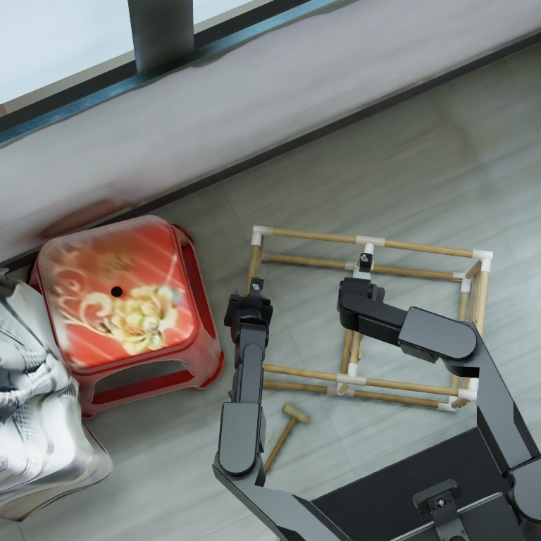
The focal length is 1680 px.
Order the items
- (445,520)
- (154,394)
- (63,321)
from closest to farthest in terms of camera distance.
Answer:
(445,520) → (63,321) → (154,394)

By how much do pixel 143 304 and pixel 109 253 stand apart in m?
0.137

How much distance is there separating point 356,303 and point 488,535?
0.587 m

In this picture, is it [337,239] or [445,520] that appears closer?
[445,520]

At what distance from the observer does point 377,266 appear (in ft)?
13.797

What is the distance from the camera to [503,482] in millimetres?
3895

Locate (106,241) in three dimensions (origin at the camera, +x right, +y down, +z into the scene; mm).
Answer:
(-366, -65, 3732)

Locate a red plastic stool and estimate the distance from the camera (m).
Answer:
(153, 254), 3.732 m

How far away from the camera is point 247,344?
3658 millimetres

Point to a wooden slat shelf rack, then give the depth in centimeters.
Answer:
(481, 277), 388.7 centimeters

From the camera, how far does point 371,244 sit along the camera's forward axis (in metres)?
3.882

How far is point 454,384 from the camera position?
4.161 m

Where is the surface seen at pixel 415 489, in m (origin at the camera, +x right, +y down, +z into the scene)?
(0.336, 0.508, 3.883)

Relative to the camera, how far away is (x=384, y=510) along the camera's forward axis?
387.3cm

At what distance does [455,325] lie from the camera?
11.605ft

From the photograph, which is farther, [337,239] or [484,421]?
[337,239]

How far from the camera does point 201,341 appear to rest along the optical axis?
3.831 metres

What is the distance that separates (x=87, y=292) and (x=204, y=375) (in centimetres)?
48.1

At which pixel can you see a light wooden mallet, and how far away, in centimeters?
[291, 411], 413.0 centimeters

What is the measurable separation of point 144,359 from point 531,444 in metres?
0.880
